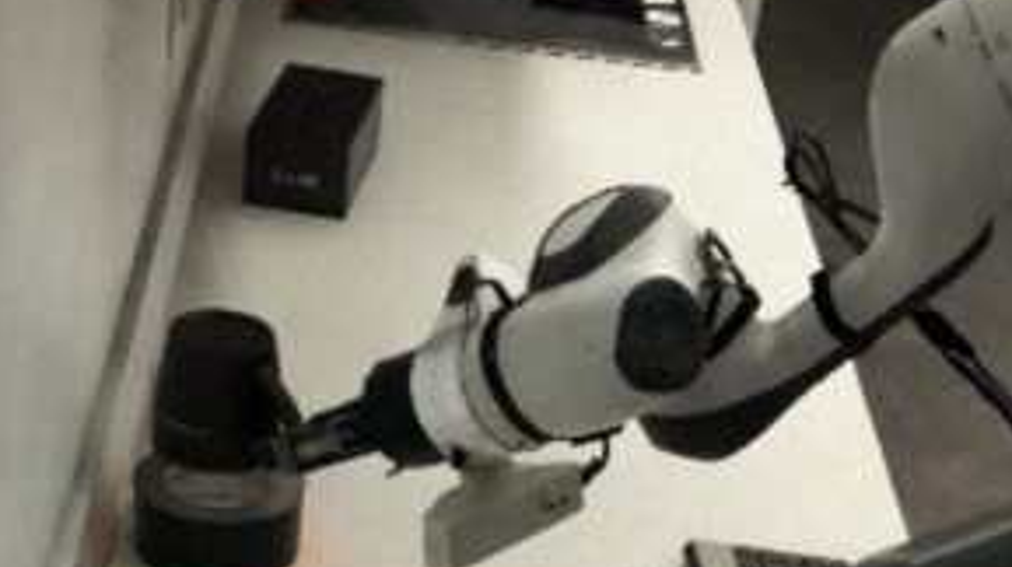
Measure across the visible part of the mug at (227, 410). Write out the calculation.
Real size: about 11.3 cm
Edges: (227, 311), (227, 476)
Size in the image = 476 - 311 = 165 px
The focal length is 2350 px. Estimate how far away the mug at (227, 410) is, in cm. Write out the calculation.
Depth = focal length * real size / size in the image = 2350 * 11.3 / 165 = 160.9 cm
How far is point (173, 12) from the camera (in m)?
2.022
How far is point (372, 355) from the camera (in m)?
2.031
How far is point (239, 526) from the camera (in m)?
1.583
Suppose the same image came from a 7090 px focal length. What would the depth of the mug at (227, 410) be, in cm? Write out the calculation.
Depth = focal length * real size / size in the image = 7090 * 11.3 / 165 = 485.6 cm
